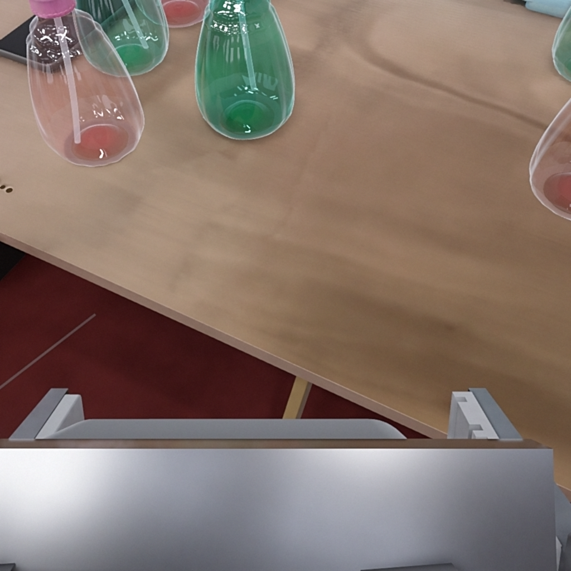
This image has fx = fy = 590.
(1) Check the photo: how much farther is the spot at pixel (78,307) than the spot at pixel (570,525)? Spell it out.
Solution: Forty-nine inches.
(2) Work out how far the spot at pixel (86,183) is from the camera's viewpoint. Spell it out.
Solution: Twenty inches.
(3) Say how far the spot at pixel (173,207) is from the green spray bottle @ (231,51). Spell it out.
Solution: Five inches.
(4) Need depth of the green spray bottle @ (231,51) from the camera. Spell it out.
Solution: Eighteen inches.
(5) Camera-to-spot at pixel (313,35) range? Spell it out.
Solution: Twenty-five inches.
